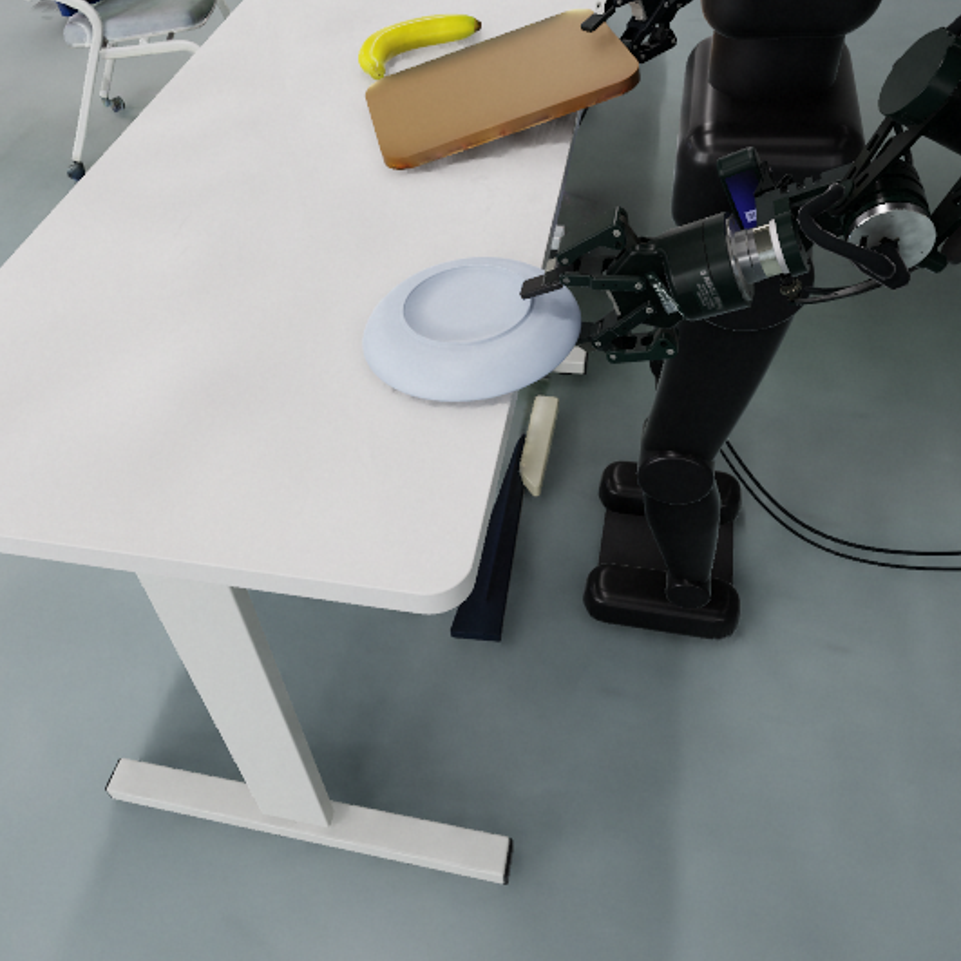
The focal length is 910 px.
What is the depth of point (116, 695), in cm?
148.0
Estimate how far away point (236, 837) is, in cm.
129.1
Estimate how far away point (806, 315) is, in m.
1.911
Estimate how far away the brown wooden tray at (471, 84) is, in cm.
105.9
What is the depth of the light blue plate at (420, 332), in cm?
80.5
